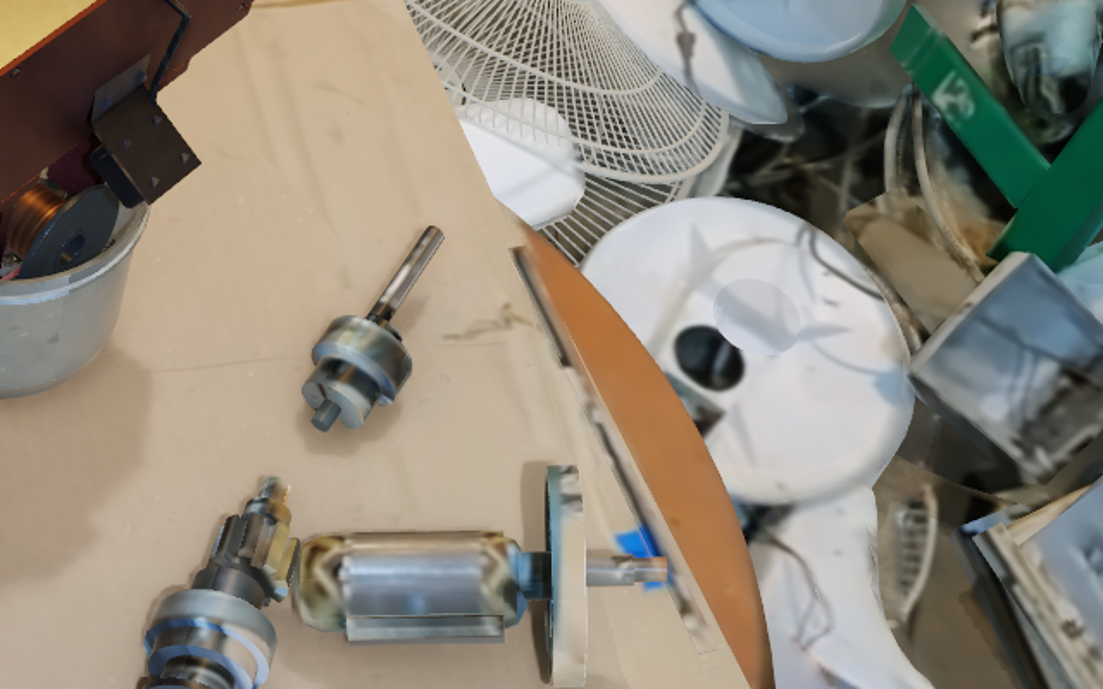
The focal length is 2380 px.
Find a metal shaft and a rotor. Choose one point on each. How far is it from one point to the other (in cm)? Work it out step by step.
Metal shaft: at (369, 379), depth ≈ 94.0 cm
Rotor: at (357, 581), depth ≈ 86.8 cm
Offset in the image plane ≈ 7.3 cm
Depth offset = 94.0 − 86.8 = 7.2 cm
Straight-line distance = √(offset in the image plane² + depth offset²) = √(7.3² + 7.2²) = 10.3 cm
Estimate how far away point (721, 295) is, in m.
1.764
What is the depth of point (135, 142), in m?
0.821
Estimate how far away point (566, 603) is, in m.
0.841
